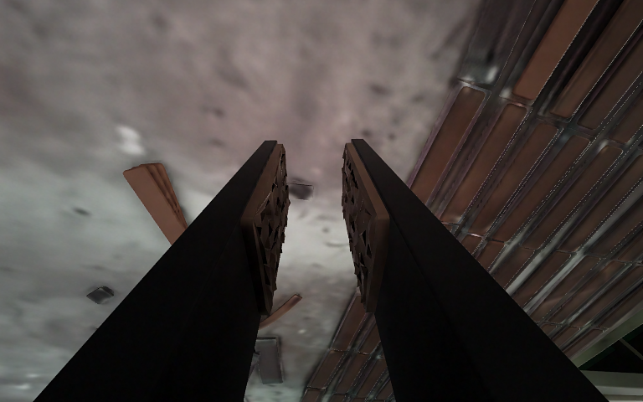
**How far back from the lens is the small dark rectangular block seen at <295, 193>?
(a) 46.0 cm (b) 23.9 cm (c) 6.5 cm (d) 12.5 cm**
(d)

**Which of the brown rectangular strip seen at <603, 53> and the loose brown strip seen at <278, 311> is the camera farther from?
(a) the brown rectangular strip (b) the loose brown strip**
(b)

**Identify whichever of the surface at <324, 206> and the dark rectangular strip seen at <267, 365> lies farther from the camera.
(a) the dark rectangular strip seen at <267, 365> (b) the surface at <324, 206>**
(a)

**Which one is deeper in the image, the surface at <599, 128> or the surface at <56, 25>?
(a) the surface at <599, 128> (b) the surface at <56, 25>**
(a)

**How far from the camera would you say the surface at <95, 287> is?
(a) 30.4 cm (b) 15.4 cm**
(b)

